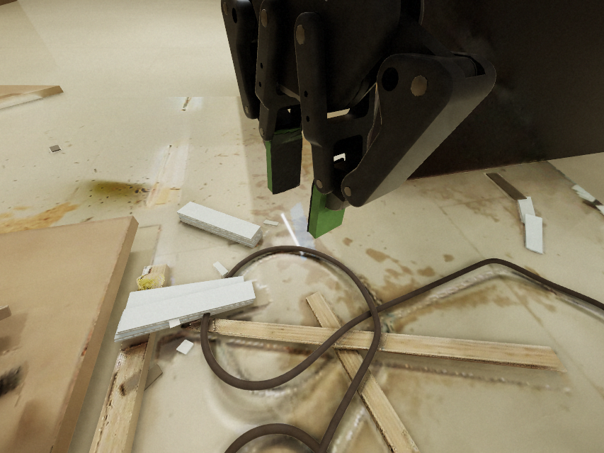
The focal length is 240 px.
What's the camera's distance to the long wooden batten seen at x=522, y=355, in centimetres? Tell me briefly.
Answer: Somewhere near 24.4 cm.
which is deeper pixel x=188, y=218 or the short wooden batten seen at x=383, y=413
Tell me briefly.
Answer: Pixel x=188, y=218, by depth.
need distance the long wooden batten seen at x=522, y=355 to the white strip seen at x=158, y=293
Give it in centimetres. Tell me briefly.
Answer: roughly 40.6 cm
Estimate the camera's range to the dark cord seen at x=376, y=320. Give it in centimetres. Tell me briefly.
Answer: 26.4 cm from the camera.
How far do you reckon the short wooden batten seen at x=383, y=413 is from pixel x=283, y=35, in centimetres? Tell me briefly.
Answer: I'd say 29.4 cm.
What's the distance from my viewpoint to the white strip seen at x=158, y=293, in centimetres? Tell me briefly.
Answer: It's roughly 28.7 cm from the lens.
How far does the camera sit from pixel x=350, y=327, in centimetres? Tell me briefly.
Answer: About 26.5 cm.
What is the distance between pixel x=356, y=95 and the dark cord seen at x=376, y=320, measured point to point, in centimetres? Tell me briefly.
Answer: Around 23.8 cm, point to point.
